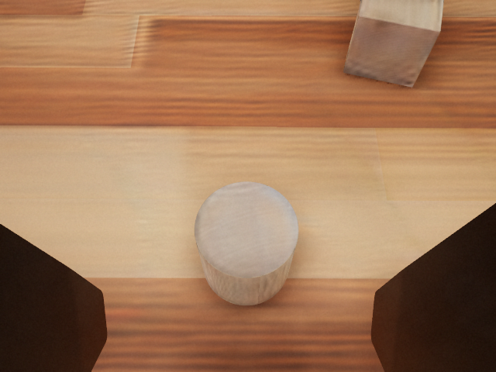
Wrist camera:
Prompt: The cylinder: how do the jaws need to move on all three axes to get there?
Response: 2 mm left, 9 mm up and 29 mm forward in the hand's frame.

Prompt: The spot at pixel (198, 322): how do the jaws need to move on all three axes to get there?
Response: 13 mm left, 27 mm down and 36 mm forward in the hand's frame.

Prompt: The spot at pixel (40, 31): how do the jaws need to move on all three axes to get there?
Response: 89 mm left, 62 mm up and 124 mm forward in the hand's frame.

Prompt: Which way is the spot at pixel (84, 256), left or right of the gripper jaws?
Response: left

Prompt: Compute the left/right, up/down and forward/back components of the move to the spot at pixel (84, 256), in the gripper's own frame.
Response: The hand-frame displacement from the fingertips to the spot at pixel (84, 256) is 52 mm left, 12 mm down and 51 mm forward.

